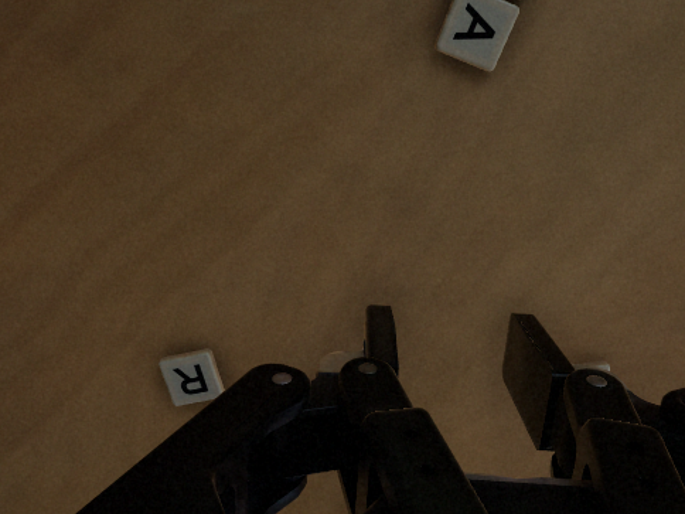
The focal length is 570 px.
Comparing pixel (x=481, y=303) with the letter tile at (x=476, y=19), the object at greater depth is pixel (x=481, y=303).
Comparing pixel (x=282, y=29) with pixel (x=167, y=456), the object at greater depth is pixel (x=282, y=29).
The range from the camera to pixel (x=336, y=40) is 167 millimeters.
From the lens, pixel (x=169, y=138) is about 176 millimeters away.
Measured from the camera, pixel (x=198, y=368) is 198 millimeters away.
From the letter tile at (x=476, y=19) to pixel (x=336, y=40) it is 40 millimeters.
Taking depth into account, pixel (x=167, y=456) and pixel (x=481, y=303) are 128 millimeters apart.
